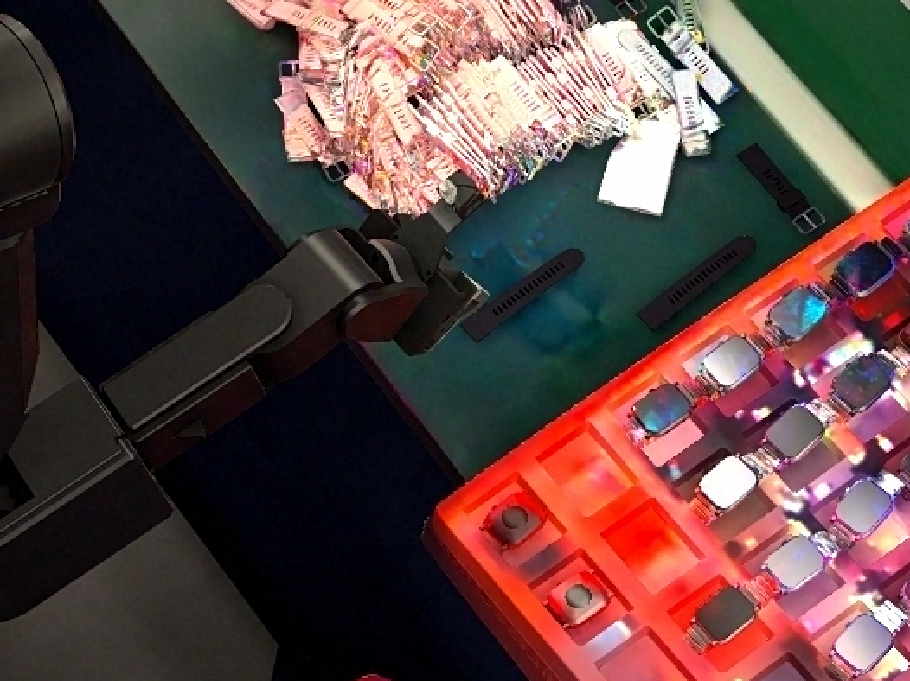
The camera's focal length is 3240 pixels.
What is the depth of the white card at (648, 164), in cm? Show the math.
True size ≈ 5.4 cm
Opposite edges: (611, 155), (672, 170)
Size in the image = √((672 - 611)² + (170 - 155)²) = 63 px
Depth = focal length × true size / size in the image = 3240 × 5.4 / 63 = 277.7 cm
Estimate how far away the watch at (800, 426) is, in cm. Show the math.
True size ≈ 7.1 cm
Opposite edges: (762, 464), (825, 402)
Size in the image = √((825 - 762)² + (464 - 402)²) = 88 px
Depth = focal length × true size / size in the image = 3240 × 7.1 / 88 = 261.4 cm
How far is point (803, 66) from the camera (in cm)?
277.3
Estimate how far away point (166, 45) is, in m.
2.754
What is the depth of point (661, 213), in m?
2.695
